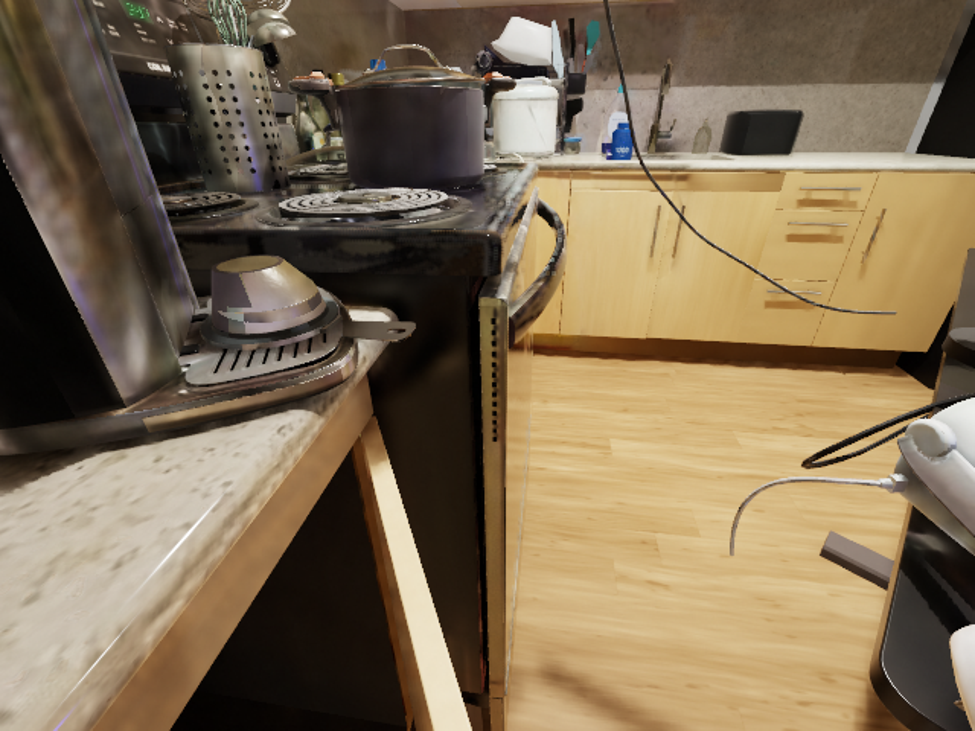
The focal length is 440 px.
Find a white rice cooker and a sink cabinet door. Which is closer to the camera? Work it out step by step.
White rice cooker: pixel (537, 105), depth ~ 166.3 cm
Sink cabinet door: pixel (613, 291), depth ~ 188.0 cm
Compare the depths: 166.3 < 188.0
Closer to the camera: white rice cooker
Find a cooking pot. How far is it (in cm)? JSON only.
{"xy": [372, 125], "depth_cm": 60.4}
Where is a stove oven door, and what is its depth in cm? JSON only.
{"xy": [509, 288], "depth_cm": 39.2}
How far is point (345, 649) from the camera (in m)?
0.619
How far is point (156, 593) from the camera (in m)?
0.152
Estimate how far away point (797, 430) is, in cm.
160.5
